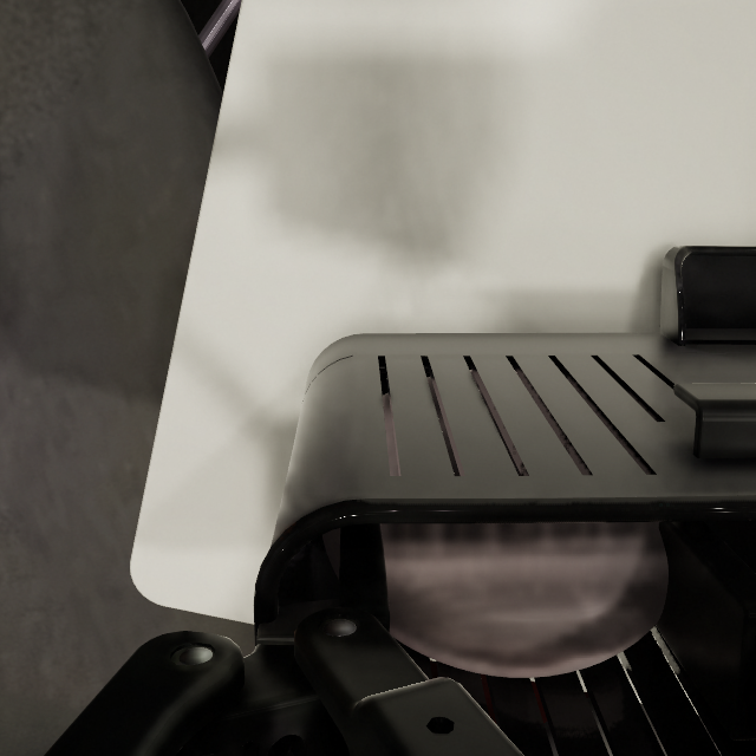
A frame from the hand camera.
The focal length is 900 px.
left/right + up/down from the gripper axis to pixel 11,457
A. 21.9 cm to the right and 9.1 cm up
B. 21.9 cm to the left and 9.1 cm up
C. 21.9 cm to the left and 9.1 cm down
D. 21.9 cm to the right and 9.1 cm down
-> C
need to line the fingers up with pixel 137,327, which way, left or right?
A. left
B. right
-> A
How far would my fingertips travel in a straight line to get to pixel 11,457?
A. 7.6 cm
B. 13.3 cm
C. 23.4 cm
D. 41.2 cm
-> D
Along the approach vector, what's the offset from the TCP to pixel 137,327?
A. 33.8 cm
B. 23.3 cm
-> A
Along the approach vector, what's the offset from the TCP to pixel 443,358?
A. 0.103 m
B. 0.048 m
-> B
